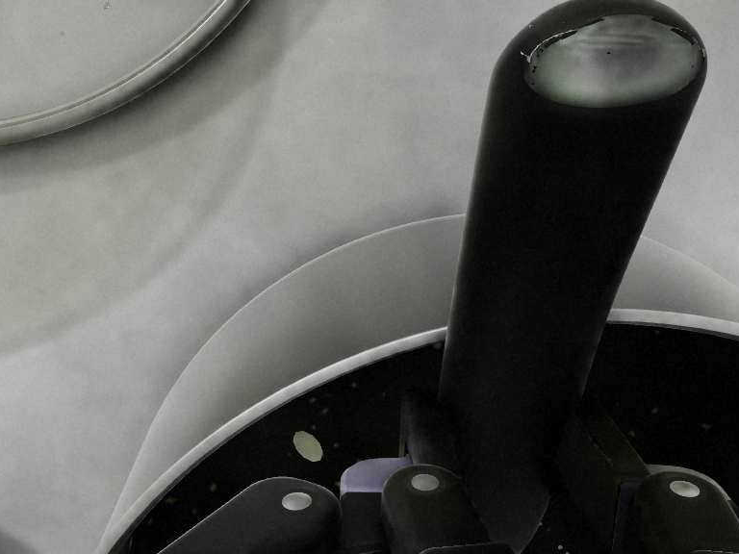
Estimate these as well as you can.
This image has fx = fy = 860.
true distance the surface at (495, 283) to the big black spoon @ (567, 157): 2.6 cm
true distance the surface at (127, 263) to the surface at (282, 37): 8.2 cm
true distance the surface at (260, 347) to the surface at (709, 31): 15.9 cm
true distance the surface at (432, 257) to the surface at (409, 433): 6.2 cm
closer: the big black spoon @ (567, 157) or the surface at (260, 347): The big black spoon @ (567, 157)
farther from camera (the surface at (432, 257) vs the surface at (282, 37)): The surface at (282, 37)
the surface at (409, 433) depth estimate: 14.9 cm
